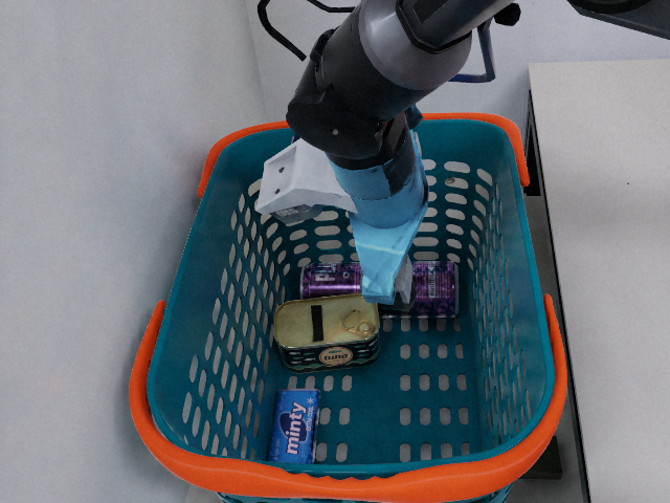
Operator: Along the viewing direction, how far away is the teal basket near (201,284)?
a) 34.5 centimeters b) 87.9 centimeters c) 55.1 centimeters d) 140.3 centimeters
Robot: c
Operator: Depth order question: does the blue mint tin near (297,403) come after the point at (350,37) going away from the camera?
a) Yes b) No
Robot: a
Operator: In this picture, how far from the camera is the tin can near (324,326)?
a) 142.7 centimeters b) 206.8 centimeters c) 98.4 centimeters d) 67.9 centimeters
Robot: d
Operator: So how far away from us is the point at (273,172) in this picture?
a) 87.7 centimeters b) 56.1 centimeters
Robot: b
